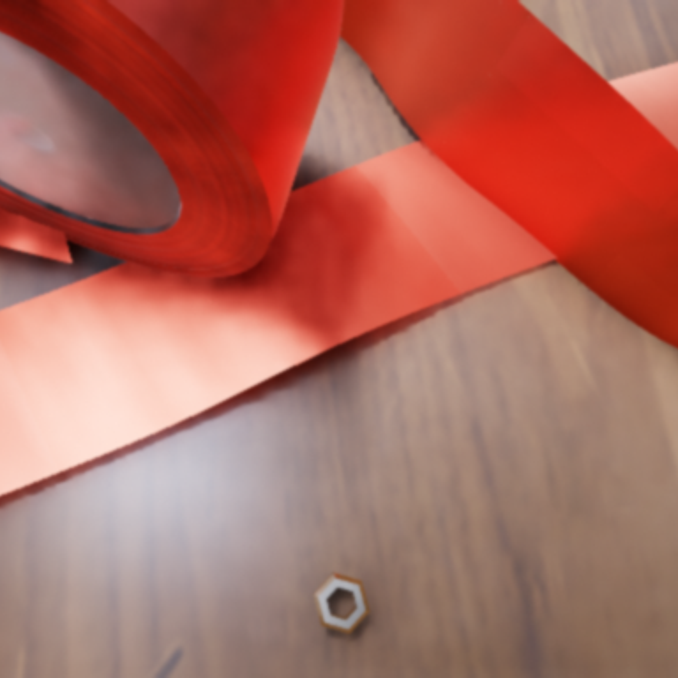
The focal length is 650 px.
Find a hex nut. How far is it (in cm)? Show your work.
Pixel: (359, 602)
Endpoints: (321, 624), (361, 581)
Size in pixels = sqrt((361 - 321)^2 + (624 - 581)^2) = 59 px
True size: about 1.1 cm
Distance = focal length * true size / size in pixels = 650 * 1.1 / 59 = 12.1 cm
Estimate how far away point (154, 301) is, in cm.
14.2
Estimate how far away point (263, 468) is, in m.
0.134
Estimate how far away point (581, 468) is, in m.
0.134
